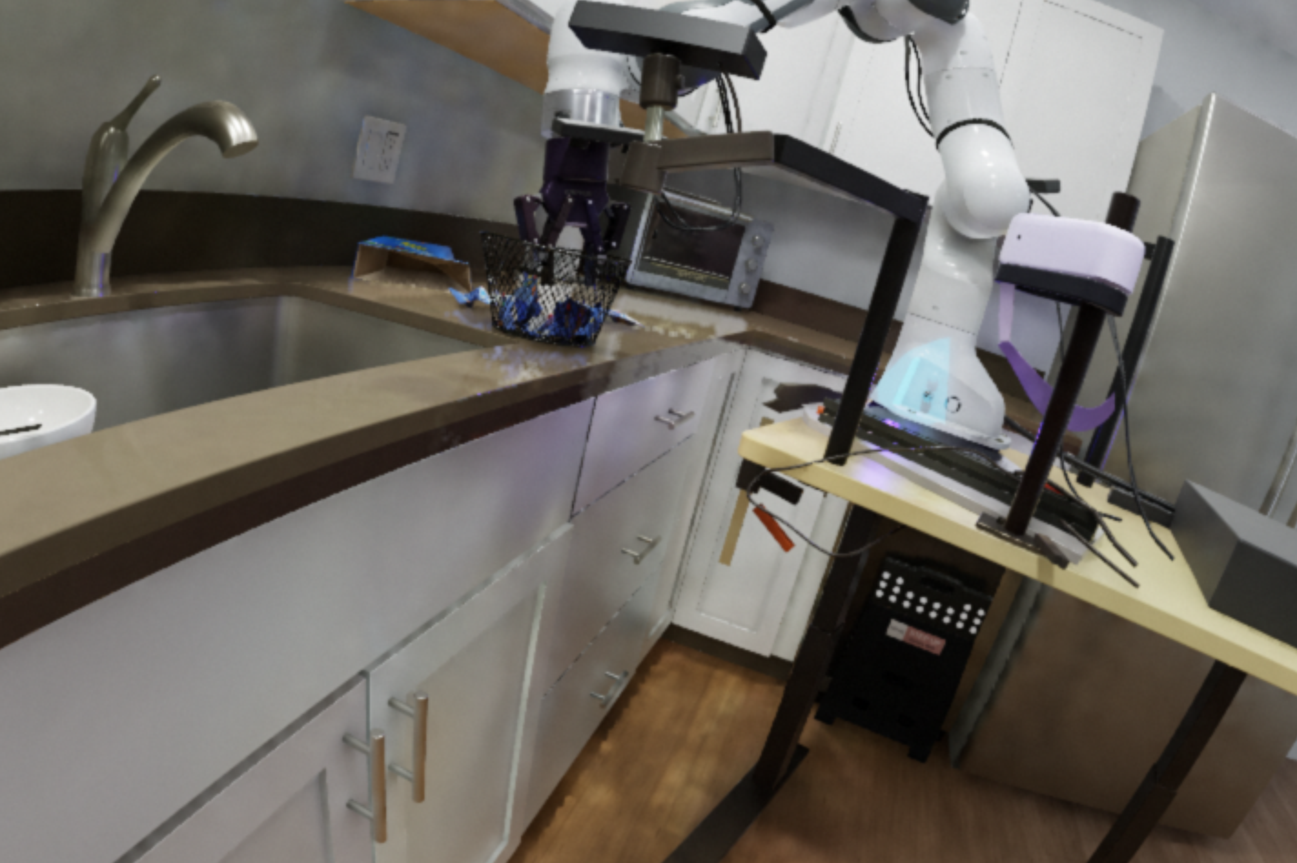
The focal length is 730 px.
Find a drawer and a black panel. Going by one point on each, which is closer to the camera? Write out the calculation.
Drawer: at (565, 732), depth ≈ 119.5 cm
Black panel: at (900, 629), depth ≈ 172.8 cm
Depths: 119.5 < 172.8
Closer: drawer
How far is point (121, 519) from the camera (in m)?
0.237
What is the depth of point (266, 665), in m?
0.389
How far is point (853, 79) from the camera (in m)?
1.700
